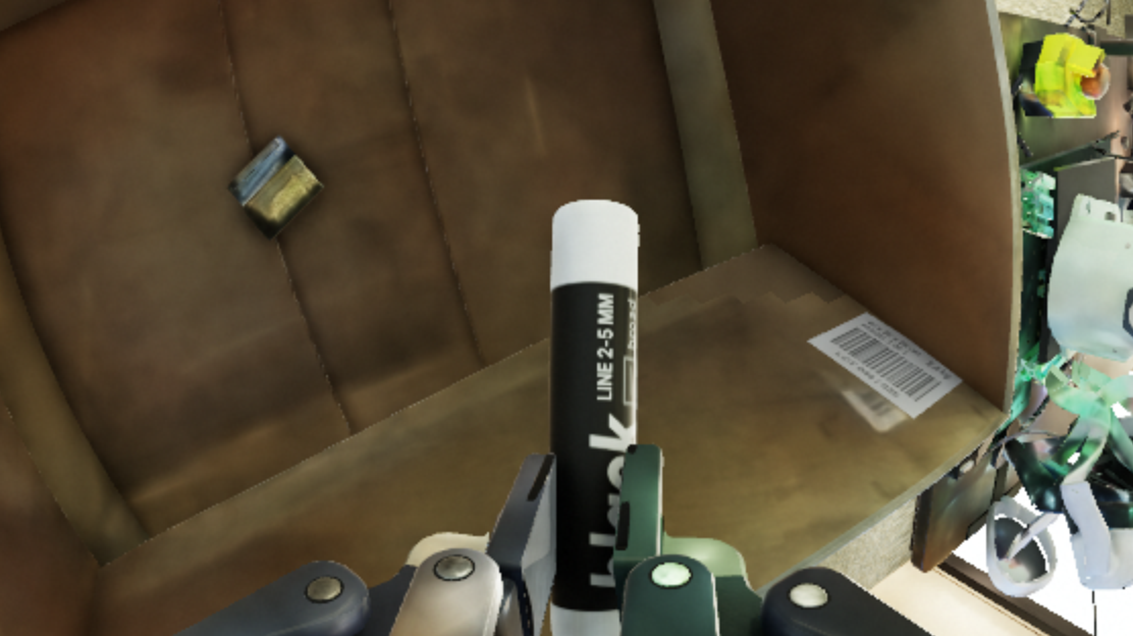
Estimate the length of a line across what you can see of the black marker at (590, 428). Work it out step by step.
True size ≈ 1.7 cm
Endpoints: (548, 428), (635, 428)
Size in pixels = 635 − 548 = 87 px
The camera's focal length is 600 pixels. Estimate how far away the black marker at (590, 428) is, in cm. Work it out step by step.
Depth = focal length × true size / size in pixels = 600 × 1.7 / 87 = 11.7 cm
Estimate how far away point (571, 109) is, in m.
0.368
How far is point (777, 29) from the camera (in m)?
0.276
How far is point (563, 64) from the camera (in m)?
0.357
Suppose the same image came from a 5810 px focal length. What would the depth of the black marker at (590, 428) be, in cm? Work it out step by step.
Depth = focal length × true size / size in pixels = 5810 × 1.7 / 87 = 113.5 cm
